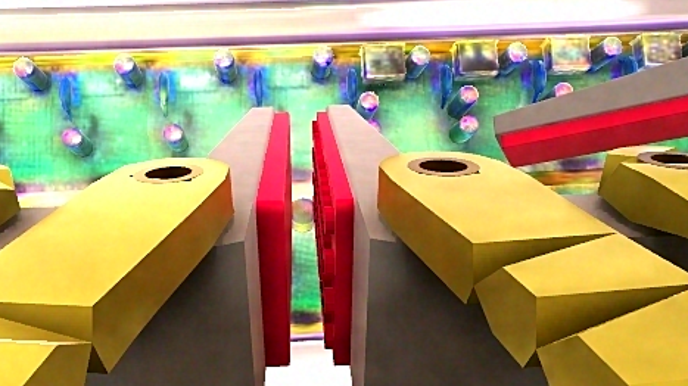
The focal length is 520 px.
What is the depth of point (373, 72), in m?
0.164
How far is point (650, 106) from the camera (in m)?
0.105
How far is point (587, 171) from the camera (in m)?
0.171
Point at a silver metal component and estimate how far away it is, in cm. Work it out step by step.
Position in the image: (391, 55)
Edge pixels: (361, 65), (404, 63)
Size in pixels = √((404 − 361)² + (65 − 63)²) = 43 px
Real size ≈ 1.4 cm
Depth = focal length × real size / size in pixels = 520 × 1.4 / 43 = 16.9 cm
